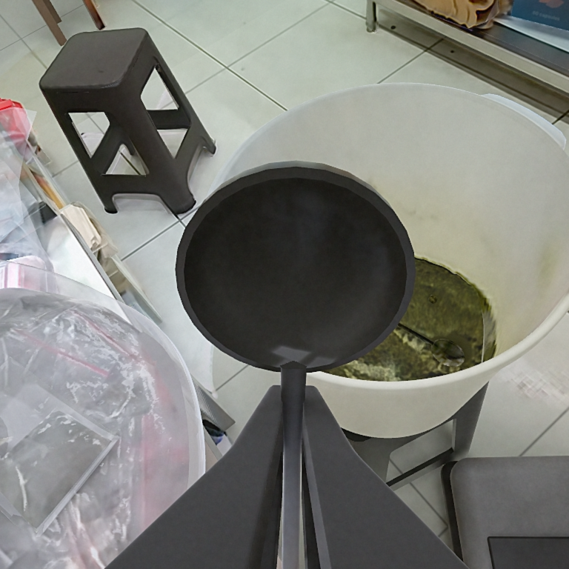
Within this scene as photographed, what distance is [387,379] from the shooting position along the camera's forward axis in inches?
25.57

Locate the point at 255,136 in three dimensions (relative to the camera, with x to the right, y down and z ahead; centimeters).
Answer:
(-3.1, -15.5, 48.7)

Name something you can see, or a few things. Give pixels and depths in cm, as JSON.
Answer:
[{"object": "dark plastic stool", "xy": [123, 69], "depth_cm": 128.5}, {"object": "black long handled spoon", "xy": [313, 283], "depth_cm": 8.8}]

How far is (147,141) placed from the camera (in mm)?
1396

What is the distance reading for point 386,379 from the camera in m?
0.650

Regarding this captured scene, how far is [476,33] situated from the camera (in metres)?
1.556

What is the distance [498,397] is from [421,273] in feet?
1.983

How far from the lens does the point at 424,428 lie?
0.567 meters

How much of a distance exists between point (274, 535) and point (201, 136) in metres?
1.702

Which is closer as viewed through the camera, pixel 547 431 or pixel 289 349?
pixel 289 349

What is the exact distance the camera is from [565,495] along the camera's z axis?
2.672 ft

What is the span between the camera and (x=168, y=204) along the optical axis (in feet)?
5.224

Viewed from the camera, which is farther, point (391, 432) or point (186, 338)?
point (186, 338)

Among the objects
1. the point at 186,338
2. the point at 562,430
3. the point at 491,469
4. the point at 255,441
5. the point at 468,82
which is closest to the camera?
the point at 255,441

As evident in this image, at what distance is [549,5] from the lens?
1451mm

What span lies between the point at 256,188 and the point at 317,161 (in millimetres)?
509

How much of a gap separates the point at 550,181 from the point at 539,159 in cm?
2.4

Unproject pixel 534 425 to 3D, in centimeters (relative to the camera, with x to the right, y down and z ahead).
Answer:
(57.7, 32.6, 106.8)
